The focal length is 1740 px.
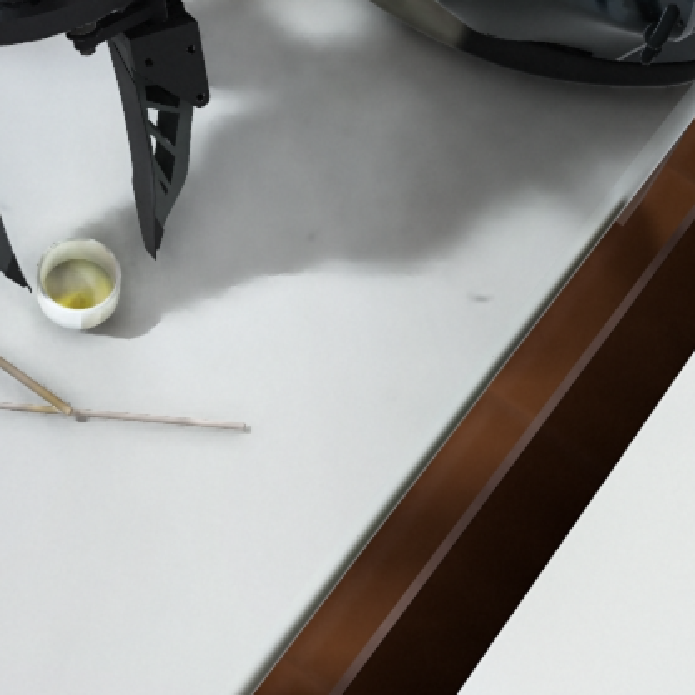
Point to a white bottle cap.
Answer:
(92, 286)

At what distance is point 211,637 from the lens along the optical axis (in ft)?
2.02

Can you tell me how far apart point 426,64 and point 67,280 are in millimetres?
179

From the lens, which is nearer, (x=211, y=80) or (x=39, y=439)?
(x=39, y=439)

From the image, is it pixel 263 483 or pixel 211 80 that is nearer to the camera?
pixel 263 483

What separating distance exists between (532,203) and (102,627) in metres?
0.24

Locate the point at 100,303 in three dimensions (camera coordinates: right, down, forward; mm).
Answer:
(-93, -17, 656)

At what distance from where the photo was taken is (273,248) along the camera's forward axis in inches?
26.71

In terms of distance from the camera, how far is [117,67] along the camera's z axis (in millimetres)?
616

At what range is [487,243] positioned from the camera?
2.275 ft

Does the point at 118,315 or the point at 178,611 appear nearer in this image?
the point at 178,611

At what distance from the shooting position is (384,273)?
68.1 cm

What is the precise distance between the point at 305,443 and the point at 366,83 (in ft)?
0.53

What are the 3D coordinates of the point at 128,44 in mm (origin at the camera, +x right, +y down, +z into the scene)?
(-74, -103, 586)

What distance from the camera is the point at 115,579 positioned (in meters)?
0.62

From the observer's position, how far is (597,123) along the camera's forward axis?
72.4 cm

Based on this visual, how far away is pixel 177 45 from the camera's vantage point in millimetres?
592

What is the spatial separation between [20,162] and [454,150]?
17.4cm
